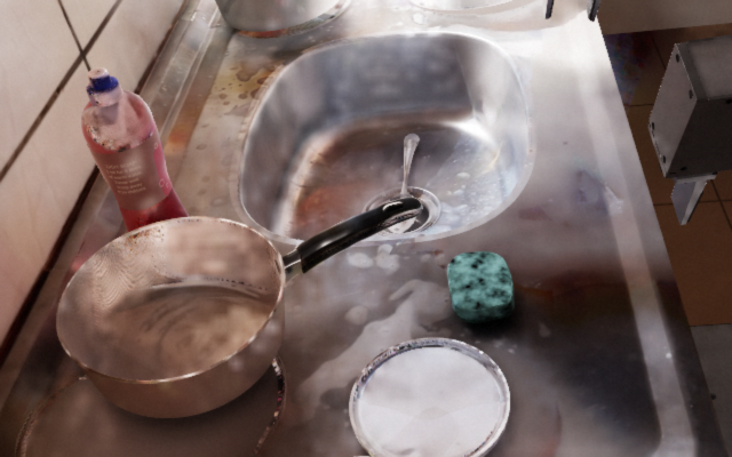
Input: Camera-to-green sponge near 475,291 range (meters)? A rough figure will do.
Output: Around 0.69 meters
Input: Camera-to-red dish soap bottle near 124,135 range (meters)? A rough figure will do.
Output: Around 0.69 meters
Input: Camera-to-spot at 241,305 range (meters)? A rough figure will do.
Output: Around 0.74 meters
Input: Camera-to-saucepan near 178,354 range (meters)? A rough figure will do.
Output: Around 0.71 meters
Input: Camera-to-white tub lid near 396,386 range (meters)? A rough figure will do.
Output: Around 0.65 meters
